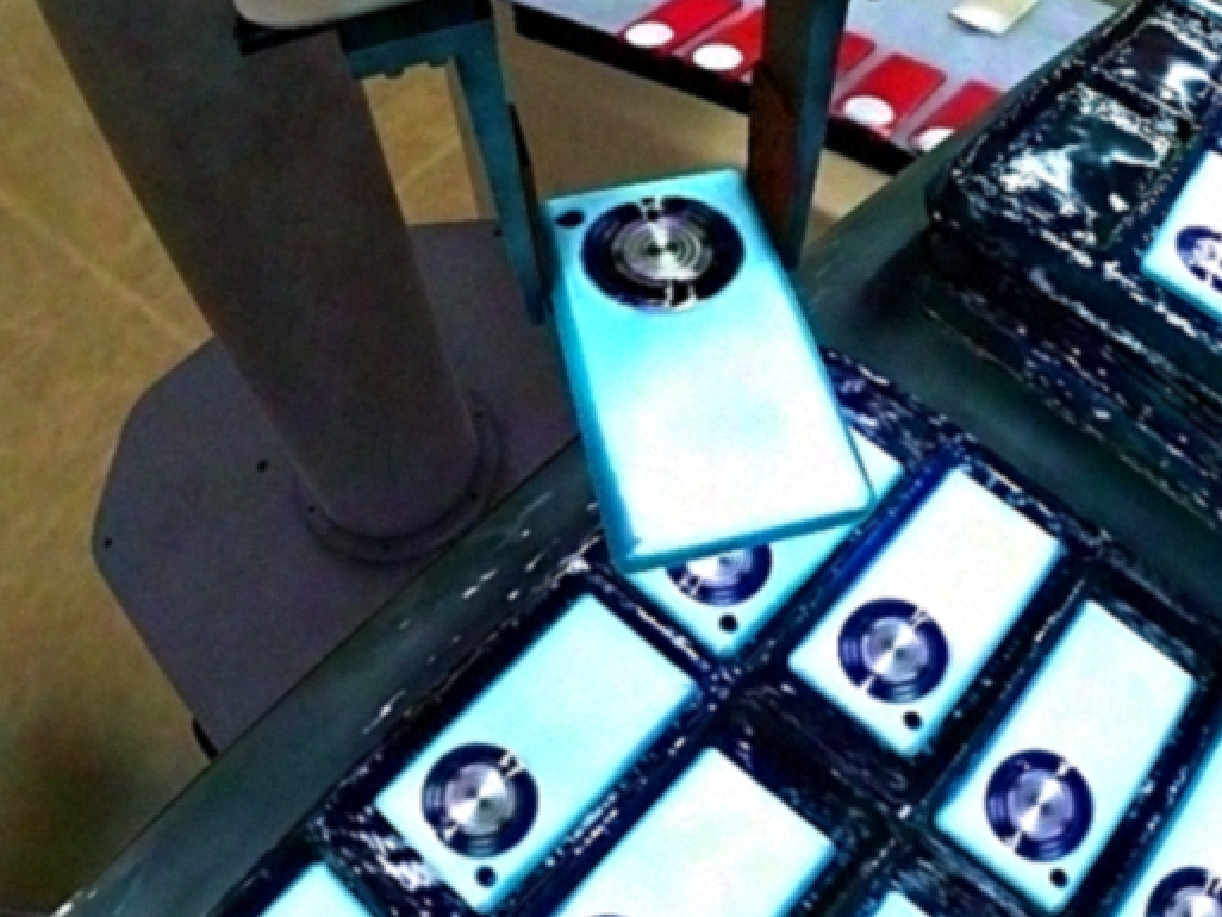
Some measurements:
Before the grasp: does the cyan smartphone near (720, 360) fit within a 5 inches grip aperture?
Answer:
yep
Give the depth of the cyan smartphone near (720, 360) relative to the camera. Report lengths in inches.
Answer:
7.8 inches
